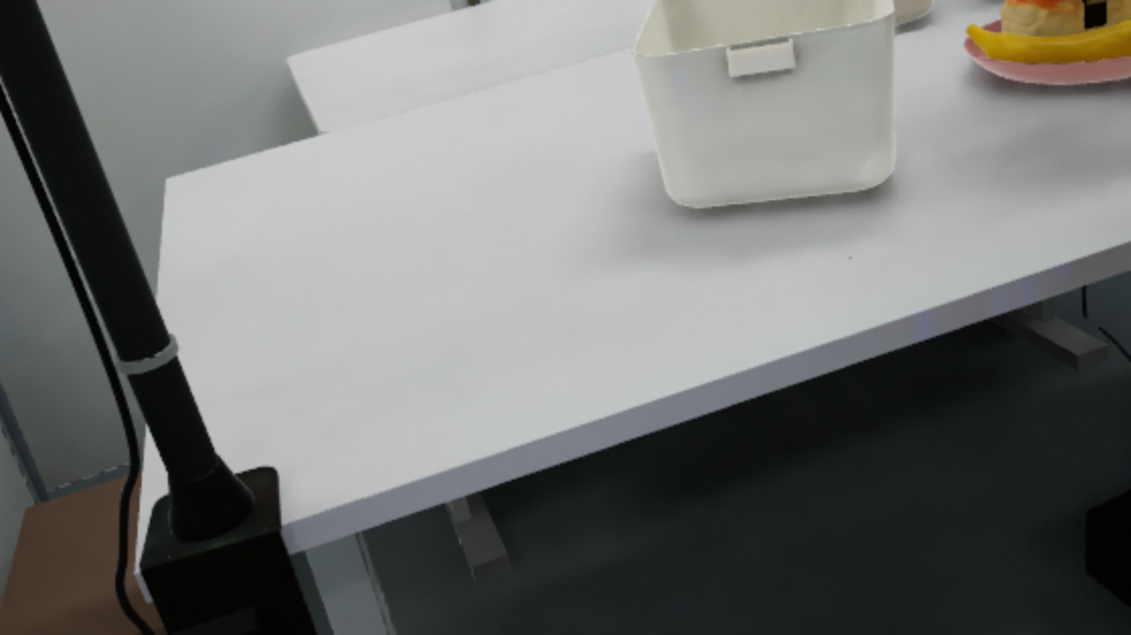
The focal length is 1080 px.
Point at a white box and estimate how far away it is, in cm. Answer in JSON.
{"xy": [707, 69], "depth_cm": 79.0}
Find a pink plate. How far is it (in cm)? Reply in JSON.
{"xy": [1123, 63], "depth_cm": 88.6}
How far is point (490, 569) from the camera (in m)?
1.682
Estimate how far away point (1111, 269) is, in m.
0.678
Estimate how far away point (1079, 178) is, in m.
0.767
